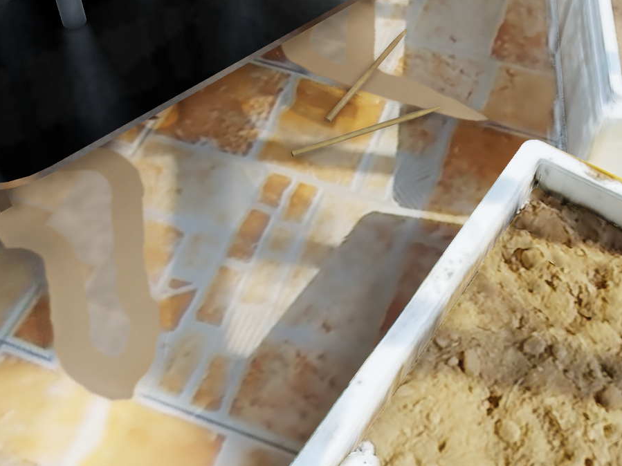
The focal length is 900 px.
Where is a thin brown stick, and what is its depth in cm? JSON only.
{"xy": [330, 141], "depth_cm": 92.0}
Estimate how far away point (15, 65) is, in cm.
80.4
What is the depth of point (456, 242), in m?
0.69
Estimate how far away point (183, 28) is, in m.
0.84
